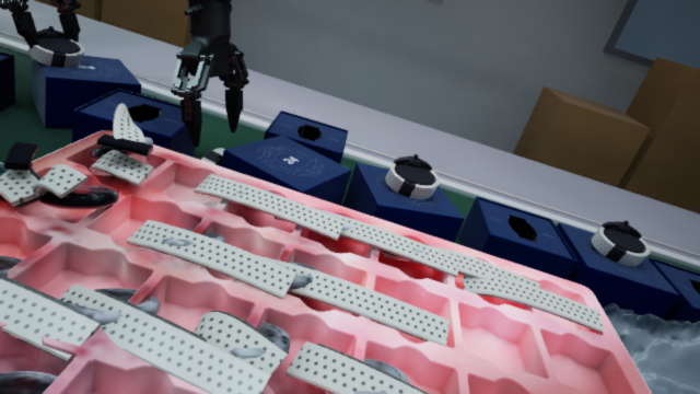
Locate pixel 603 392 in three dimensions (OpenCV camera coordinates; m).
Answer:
(0.192, 0.148, 0.361)

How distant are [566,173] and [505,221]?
71.9 cm

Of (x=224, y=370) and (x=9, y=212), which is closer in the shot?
(x=224, y=370)

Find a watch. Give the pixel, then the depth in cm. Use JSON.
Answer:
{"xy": [53, 55], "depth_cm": 67.6}

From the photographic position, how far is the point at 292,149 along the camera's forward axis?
0.669 metres

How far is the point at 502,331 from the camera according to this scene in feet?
1.236

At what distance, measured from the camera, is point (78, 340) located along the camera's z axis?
0.784 ft

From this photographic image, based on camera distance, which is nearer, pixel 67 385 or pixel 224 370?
pixel 67 385

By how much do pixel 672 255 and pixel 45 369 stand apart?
3.445 ft

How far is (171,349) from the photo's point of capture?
0.809ft

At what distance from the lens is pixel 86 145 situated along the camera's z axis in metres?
0.420

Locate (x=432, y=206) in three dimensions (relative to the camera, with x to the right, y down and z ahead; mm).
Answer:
(110, 12, 633)

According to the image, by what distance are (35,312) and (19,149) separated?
0.463 ft

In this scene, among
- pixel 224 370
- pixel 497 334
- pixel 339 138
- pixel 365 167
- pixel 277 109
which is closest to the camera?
pixel 224 370

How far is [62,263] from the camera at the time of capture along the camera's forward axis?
0.305 meters

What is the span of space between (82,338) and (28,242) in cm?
10.5

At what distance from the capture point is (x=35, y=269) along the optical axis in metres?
0.280

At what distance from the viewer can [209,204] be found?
17.13 inches
